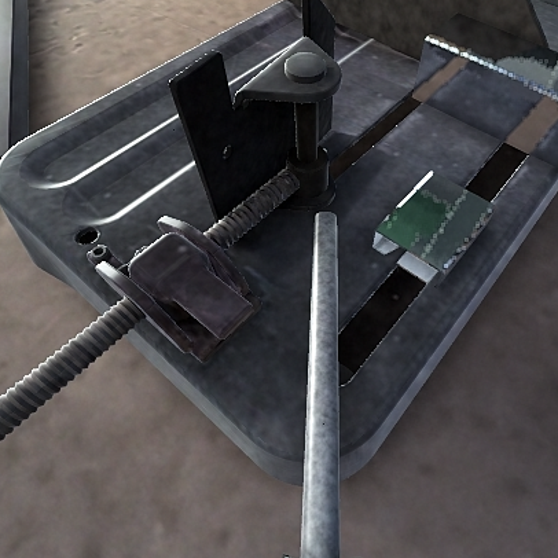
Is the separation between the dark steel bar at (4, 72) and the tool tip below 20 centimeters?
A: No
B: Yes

A: No

